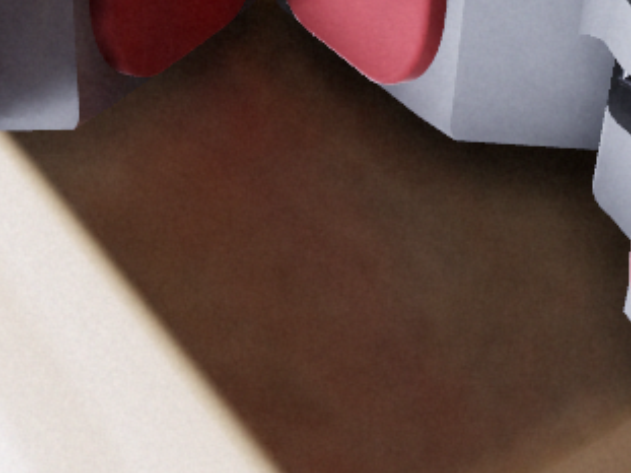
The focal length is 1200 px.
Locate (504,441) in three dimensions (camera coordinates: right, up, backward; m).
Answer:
(0.014, -0.015, -0.091)

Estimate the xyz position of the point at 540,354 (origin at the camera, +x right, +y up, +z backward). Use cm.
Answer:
(1.8, -0.9, -9.7)

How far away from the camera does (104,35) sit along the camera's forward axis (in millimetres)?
102

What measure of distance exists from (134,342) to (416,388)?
0.081 feet

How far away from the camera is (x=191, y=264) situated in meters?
0.104

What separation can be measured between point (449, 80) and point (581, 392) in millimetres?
29

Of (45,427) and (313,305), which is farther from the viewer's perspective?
(45,427)

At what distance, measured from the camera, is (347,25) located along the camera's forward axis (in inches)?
4.47

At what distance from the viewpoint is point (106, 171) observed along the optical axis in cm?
11.3

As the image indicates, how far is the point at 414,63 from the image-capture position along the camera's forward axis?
0.105m

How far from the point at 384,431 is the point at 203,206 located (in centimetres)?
3.0

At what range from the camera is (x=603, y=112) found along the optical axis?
0.104m

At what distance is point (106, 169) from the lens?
113 mm

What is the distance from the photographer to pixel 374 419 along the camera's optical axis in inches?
3.61

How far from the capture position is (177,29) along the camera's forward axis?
0.112 meters

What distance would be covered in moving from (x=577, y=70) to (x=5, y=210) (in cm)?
6.0

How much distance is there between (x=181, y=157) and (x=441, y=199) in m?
0.025

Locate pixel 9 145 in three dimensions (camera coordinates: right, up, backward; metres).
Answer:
(-0.030, 0.009, -0.117)
